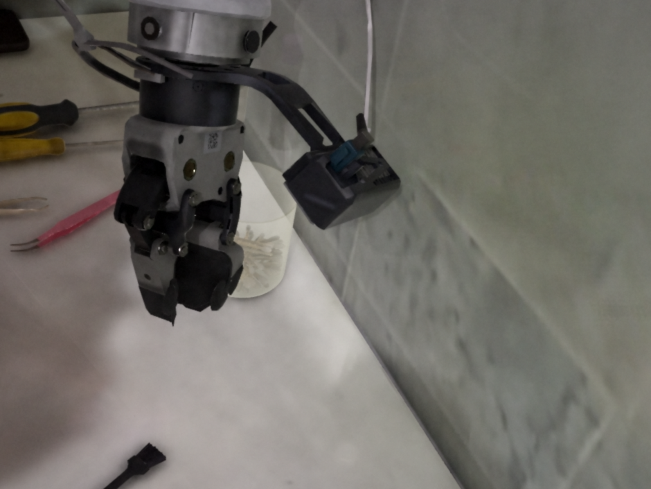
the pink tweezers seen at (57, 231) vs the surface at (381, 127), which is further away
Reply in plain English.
Farther: the pink tweezers seen at (57, 231)
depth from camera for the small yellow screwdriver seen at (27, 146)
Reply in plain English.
About 71.0 centimeters.
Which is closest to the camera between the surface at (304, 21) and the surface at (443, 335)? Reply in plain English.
It looks like the surface at (443, 335) is nearer.
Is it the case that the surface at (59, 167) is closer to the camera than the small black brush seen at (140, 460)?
no
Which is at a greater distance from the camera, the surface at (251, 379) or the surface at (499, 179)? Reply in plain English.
It's the surface at (251, 379).
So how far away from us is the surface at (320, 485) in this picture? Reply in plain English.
Roughly 52.9 centimeters from the viewpoint.
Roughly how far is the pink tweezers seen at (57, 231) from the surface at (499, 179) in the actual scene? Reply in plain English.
My estimate is 36.4 centimeters.
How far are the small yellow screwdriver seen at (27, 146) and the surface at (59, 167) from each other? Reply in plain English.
That's roughly 3.2 centimeters.
